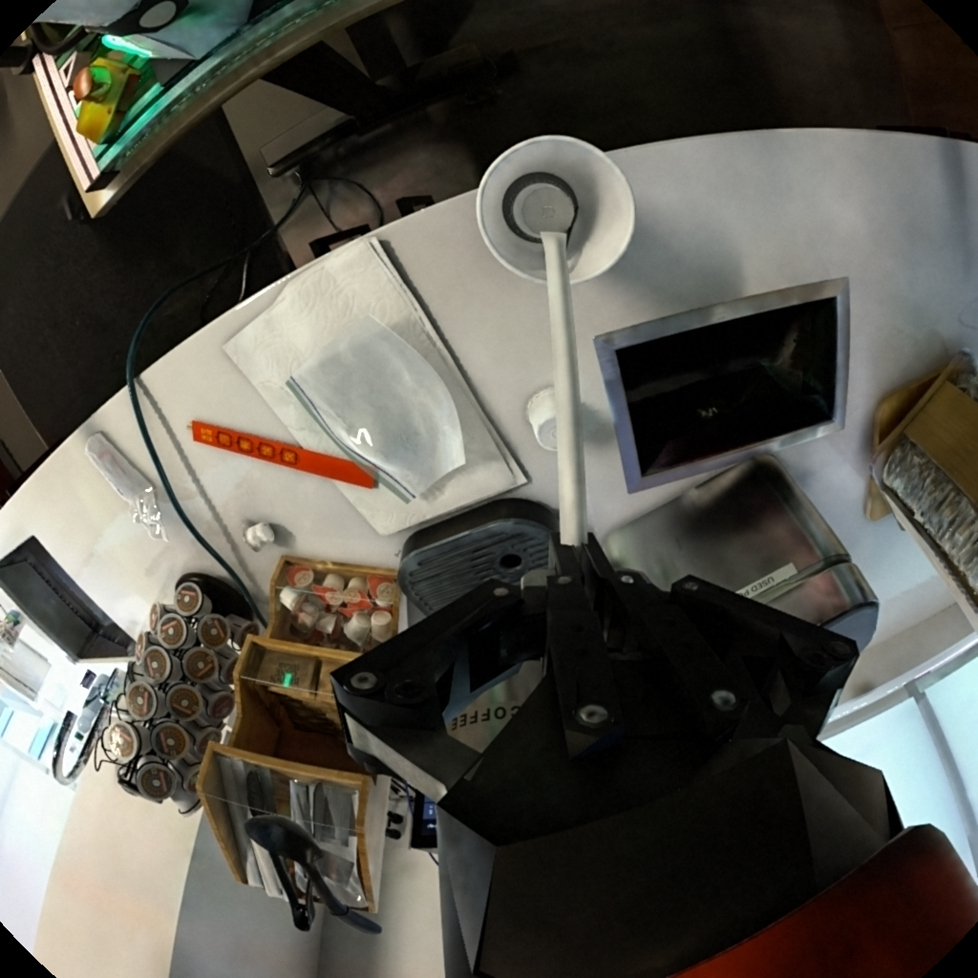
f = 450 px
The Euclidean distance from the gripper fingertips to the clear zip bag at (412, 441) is 27.6 centimeters.
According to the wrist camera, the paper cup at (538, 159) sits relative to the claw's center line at 21.0 centimeters up.
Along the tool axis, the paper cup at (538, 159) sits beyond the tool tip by 13.0 centimeters.
